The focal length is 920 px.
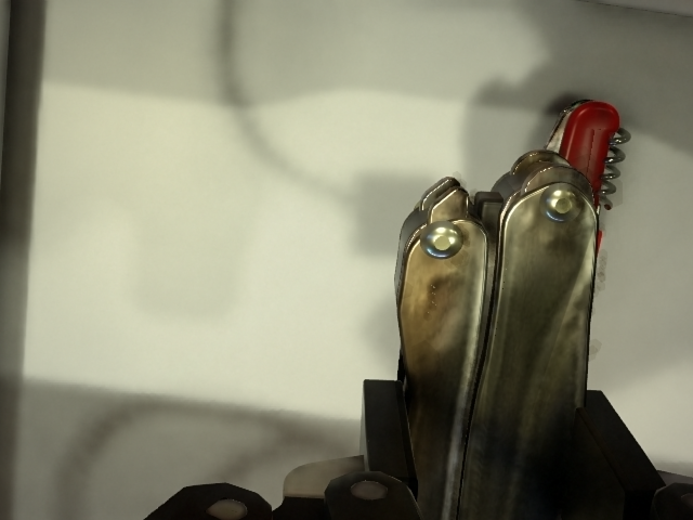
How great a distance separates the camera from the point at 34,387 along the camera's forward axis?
0.332m

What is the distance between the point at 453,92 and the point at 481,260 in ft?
0.575

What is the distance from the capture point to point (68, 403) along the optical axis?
1.096 ft

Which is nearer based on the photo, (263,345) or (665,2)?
(665,2)

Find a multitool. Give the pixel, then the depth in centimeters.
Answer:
[524,378], 15.5 centimeters

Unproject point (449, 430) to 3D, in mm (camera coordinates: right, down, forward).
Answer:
(18, 29, 158)

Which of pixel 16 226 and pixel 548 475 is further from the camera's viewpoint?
pixel 16 226

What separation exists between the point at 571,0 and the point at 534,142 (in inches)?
1.91

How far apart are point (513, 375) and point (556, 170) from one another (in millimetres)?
35

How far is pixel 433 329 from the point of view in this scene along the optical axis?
0.504 feet

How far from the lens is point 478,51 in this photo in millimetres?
312

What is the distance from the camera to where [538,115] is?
1.044 feet

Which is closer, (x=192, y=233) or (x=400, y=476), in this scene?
(x=400, y=476)

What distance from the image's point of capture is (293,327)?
0.332m

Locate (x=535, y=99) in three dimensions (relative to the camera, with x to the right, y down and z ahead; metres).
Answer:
(0.065, -0.055, 0.317)

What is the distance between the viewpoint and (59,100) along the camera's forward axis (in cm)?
30.9

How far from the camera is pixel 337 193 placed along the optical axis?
321 millimetres

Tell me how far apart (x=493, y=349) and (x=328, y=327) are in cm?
18.1
